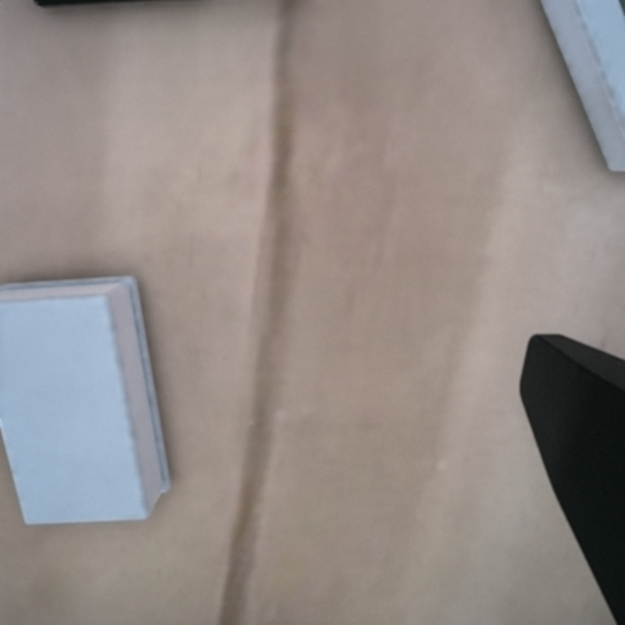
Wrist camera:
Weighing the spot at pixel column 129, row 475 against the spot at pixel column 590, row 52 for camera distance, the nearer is the spot at pixel column 590, row 52.
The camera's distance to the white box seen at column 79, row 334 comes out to four inches.
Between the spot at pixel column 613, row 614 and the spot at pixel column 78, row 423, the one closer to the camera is the spot at pixel column 613, row 614.
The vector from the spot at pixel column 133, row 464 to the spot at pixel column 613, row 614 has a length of four inches.
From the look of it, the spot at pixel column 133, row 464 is five inches from the camera.
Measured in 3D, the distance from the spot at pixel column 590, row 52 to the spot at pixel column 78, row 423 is five inches.
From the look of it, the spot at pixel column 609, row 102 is four inches from the camera.
